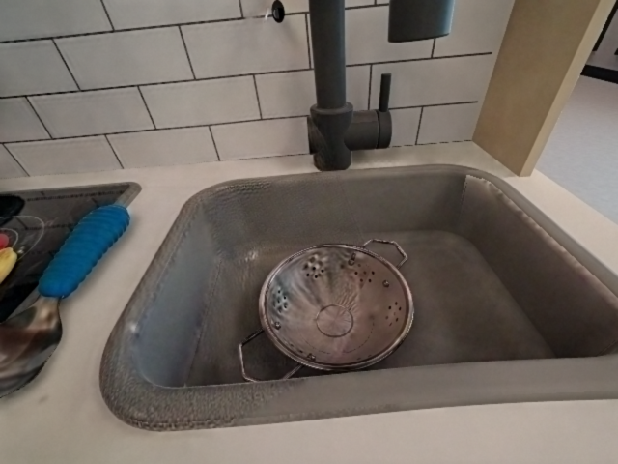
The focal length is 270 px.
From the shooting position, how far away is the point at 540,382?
0.098 m

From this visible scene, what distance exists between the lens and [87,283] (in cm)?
15.9

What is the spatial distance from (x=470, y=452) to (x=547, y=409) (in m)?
0.034

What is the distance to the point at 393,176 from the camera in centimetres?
22.6

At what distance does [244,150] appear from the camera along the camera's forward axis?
0.272 meters

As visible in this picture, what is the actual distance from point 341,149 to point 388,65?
0.082m

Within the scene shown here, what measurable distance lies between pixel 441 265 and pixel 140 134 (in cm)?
30.0

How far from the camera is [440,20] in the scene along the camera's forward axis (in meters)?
0.107

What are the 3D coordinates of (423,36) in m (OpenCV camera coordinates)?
(0.046, -0.078, 0.109)

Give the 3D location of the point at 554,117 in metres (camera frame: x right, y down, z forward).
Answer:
(0.166, -0.077, 0.185)

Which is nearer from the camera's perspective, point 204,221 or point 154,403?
point 154,403

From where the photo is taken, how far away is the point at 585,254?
0.143 metres

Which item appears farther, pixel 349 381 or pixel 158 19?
pixel 158 19

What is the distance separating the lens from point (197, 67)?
22.6 cm

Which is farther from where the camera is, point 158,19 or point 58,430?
point 158,19

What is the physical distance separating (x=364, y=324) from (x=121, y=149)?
0.905 ft

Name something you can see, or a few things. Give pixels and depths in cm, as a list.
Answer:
- blue handled metal utensil (45, 331): 13.3 cm
- silver strainer (332, 322): 20.0 cm
- tap lever (380, 113): 22.0 cm

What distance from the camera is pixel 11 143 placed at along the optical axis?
261 millimetres
